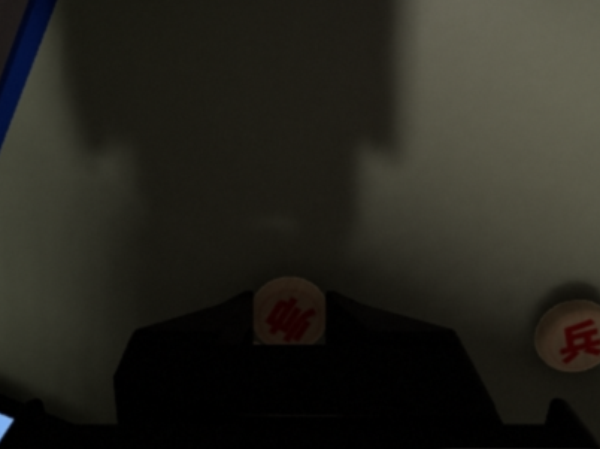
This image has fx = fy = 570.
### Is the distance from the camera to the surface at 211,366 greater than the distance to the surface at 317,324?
Nope.

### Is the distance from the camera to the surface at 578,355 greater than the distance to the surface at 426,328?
Yep.

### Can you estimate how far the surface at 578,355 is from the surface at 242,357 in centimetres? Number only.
14.1

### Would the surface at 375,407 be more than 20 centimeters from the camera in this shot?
Nope.

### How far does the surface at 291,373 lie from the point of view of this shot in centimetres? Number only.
10.7

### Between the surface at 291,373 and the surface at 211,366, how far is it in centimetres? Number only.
1.6

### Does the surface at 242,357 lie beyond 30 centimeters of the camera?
Nope.

